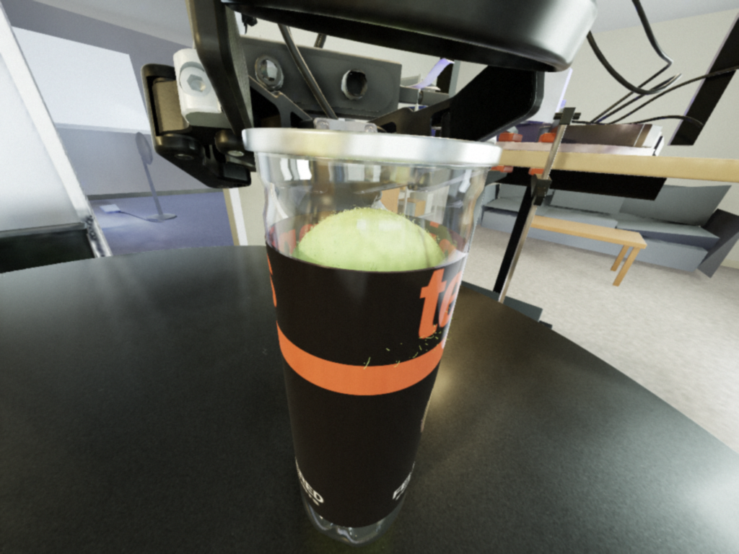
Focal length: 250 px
### The tennis ball can near x=390, y=217 nearer to the lens than the surface at x=602, y=443?
yes

### Can you tell me whether the surface at x=639, y=129 or the surface at x=280, y=457 is closer to the camera?
surface at x=280, y=457

### Assess if the surface at x=363, y=6 is at a larger distance from the camera than the surface at x=517, y=237.
no

### the camera and the surface at x=12, y=311 less than 0.62 metres apart?
yes

### Any idea how far the surface at x=639, y=129 is from the tennis ball can near x=390, y=217? In meters, please. No need to be exact. Number only.
0.51

### Along the viewing direction, how far away is the surface at x=711, y=480? In meters, please. No need to be exact. Number only.
0.19

### Give the 3D distance separating the surface at x=12, y=311 and the surface at x=517, y=237. In meters, please. No need to be exact. Number only.
1.72

### how far the surface at x=280, y=457 from the surface at x=602, y=443
In meters, please. No need to be exact. Number only.
0.27

